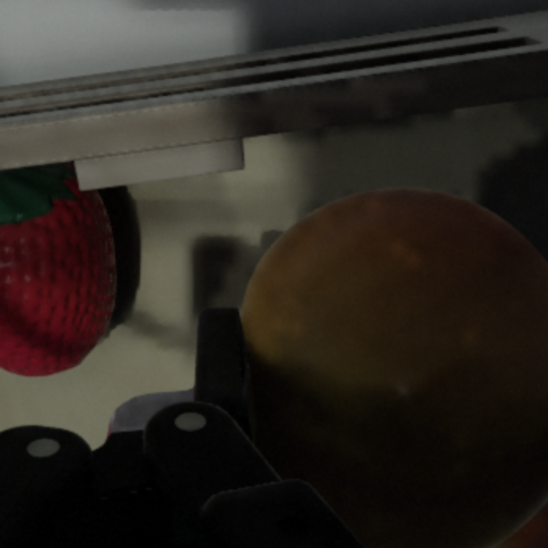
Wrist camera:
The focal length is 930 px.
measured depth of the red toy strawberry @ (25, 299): 180 mm.
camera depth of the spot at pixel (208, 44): 209 mm.
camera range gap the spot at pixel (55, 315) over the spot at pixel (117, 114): 24 mm.
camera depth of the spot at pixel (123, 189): 214 mm.
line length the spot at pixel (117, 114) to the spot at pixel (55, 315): 47 mm.
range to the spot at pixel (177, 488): 108 mm.
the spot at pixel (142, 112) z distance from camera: 161 mm.
